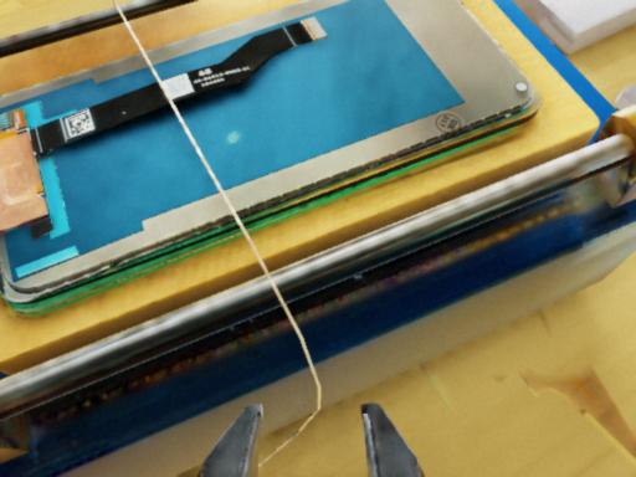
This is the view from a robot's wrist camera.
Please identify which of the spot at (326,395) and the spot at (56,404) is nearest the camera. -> the spot at (56,404)
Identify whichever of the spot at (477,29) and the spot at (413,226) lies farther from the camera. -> the spot at (477,29)
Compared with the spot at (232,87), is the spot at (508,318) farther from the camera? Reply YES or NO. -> YES
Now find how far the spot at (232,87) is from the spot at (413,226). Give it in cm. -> roughly 7.1 centimetres
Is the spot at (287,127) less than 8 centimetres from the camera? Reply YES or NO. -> NO
